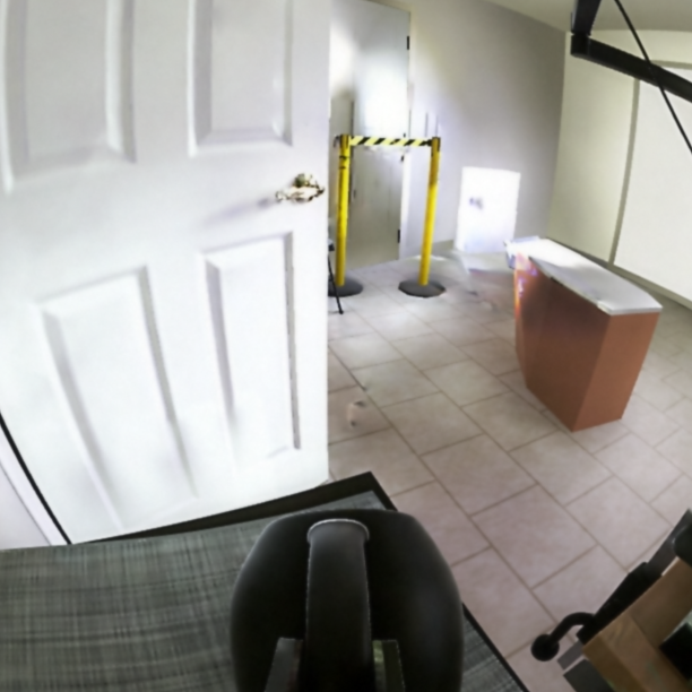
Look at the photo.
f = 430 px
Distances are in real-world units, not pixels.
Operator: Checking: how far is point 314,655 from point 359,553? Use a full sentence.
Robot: The distance separating point 314,655 and point 359,553 is roughly 1.5 inches.
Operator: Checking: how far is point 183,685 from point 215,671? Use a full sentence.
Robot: The distance separating point 183,685 and point 215,671 is roughly 0.8 inches.
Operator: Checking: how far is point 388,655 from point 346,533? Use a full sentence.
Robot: The distance separating point 388,655 and point 346,533 is roughly 2.0 inches.
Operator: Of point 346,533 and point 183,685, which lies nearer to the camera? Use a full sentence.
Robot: Of point 346,533 and point 183,685, the camera is closer to point 346,533.
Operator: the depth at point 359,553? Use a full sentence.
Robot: Point 359,553 has a depth from the camera of 4.9 inches.
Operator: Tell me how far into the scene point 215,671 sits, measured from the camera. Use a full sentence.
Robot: The estimated depth of point 215,671 from the camera is 7.4 inches.
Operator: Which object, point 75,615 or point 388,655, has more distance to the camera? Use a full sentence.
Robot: Of point 75,615 and point 388,655, the one farther from the camera is point 75,615.
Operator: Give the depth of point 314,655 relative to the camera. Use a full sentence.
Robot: From the viewpoint of this photo, point 314,655 is 3.7 inches away.
